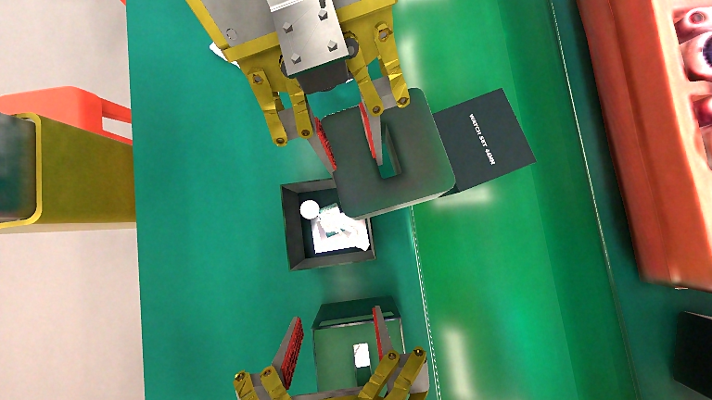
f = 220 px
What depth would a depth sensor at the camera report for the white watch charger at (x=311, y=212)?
about 32.2 centimeters

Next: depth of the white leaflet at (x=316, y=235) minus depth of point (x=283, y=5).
about 23.6 centimeters

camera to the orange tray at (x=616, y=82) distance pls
about 34.0 centimeters

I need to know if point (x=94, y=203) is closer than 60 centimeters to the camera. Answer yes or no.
yes

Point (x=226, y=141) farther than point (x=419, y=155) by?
about 15.3 centimeters

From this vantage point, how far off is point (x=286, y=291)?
about 33.3 centimeters

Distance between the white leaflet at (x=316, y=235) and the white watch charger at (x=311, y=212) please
about 3.8 centimeters

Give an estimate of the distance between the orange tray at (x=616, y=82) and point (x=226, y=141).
about 61.5 centimeters

